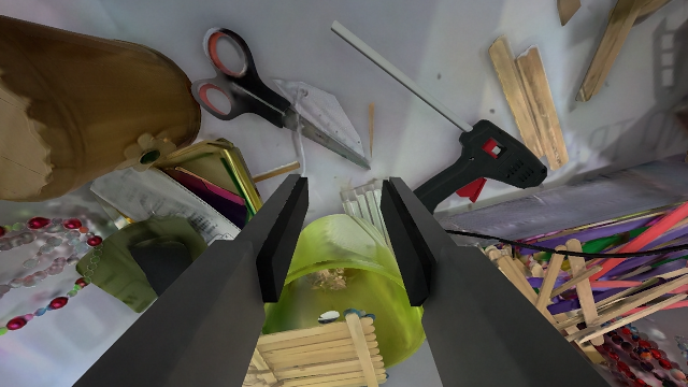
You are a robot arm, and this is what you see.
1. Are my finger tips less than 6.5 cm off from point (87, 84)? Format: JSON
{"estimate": false}
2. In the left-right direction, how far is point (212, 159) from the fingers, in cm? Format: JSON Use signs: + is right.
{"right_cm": -12.4}
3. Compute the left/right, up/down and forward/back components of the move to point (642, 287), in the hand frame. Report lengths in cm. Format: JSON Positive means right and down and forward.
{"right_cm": 26.4, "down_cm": 12.0, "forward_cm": 5.9}
